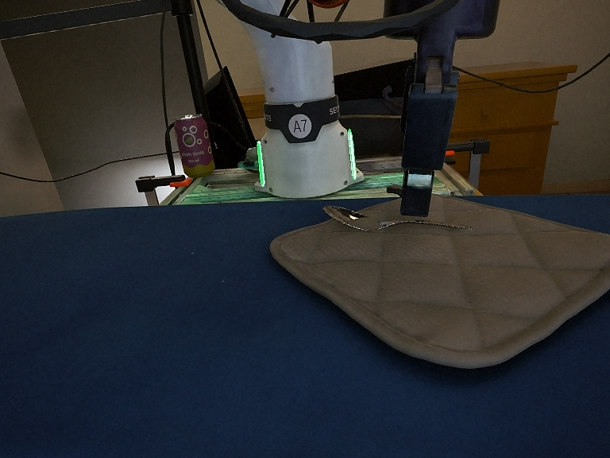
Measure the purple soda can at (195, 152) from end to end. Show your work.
True span ≈ 12.2 cm
Edge pixels: (188, 115), (200, 177)
Span in the image = √((200 - 188)² + (177 - 115)²) = 63 px
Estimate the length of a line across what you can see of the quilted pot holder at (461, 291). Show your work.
True span ≈ 21.6 cm
Edge pixels: (271, 241), (581, 310)
Span in the image = √((581 - 271)² + (310 - 241)²) = 318 px
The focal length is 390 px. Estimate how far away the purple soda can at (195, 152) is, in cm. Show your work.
Distance from the camera = focal length · true span / span in the image = 390 · 12.2 / 63 = 75.5 cm
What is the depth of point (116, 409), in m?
0.183
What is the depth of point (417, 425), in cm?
16.4
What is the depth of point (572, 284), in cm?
23.5
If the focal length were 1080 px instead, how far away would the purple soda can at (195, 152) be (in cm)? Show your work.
Distance from the camera = focal length · true span / span in the image = 1080 · 12.2 / 63 = 209.1 cm
